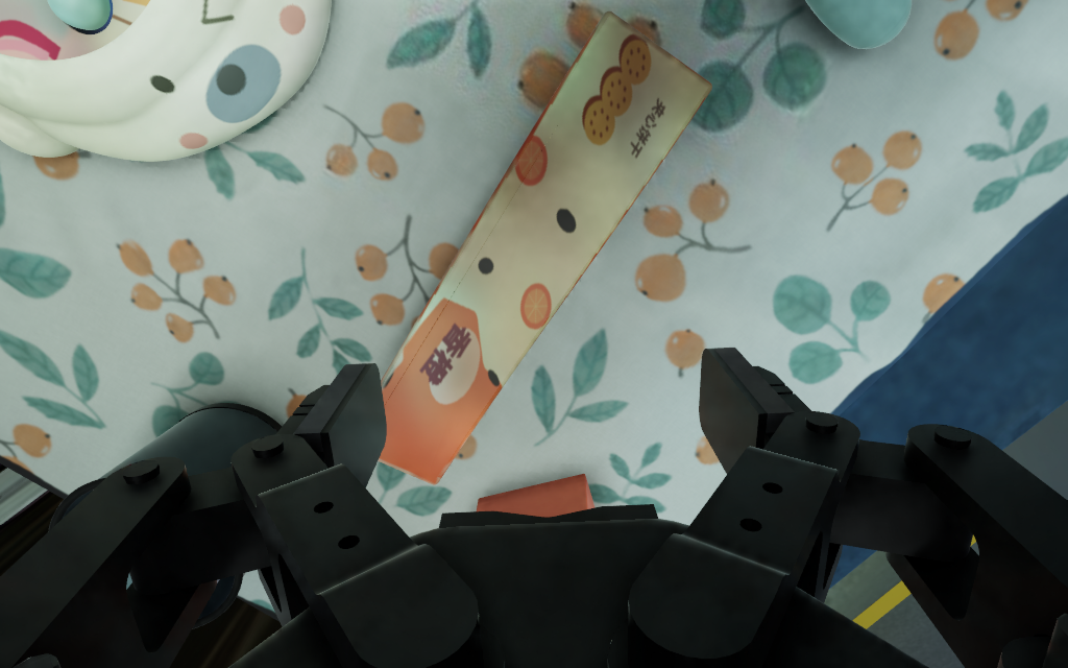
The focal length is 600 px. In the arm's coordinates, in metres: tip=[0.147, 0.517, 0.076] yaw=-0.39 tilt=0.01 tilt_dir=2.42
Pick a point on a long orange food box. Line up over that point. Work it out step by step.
Long orange food box: at (553, 224)
Going straight down, the gripper lands at: (537, 278)
Error right in the picture ≈ 0.007 m
Error up in the picture ≈ 0.022 m
Picture right, in the arm's axes = (cos(yaw), sin(yaw)) = (cos(-0.39), sin(-0.39)) = (0.925, -0.380)
Picture up, in the arm's axes = (-sin(yaw), cos(yaw)) = (0.380, 0.925)
Move = error right × picture right + error up × picture up = 0.007 × (0.925, -0.380) + 0.022 × (0.380, 0.925) = (0.015, 0.018) m
Target = tip + move = (0.147, 0.517) + (0.015, 0.018) = (0.162, 0.535) m
Length of the move = √(0.015² + 0.018²) = 0.023 m
Lined up already (within 0.02 m)? 0.023 ≥ 0.02, so no
